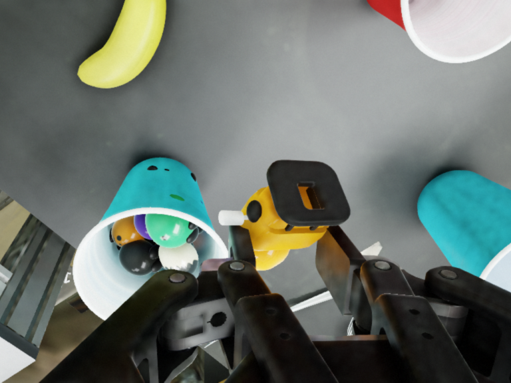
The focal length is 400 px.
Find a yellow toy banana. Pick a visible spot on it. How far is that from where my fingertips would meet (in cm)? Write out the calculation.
Where the fingertips would meet: at (280, 243), depth ≈ 17.3 cm
Yellow toy banana: at (140, 17), depth ≈ 25.7 cm
Forward = object depth - fingertip depth = 25.7 - 17.3 = 8.4 cm
Right of the fingertips ≈ -7.7 cm
Down from the fingertips ≈ -13.3 cm
Straight-line distance = sqrt(forward^2 + right^2 + down^2) = sqrt(8.4^2 + (-7.7)^2 + (-13.3)^2) = 17.5 cm
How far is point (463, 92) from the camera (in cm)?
32.8
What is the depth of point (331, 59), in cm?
30.7
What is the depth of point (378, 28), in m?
0.299
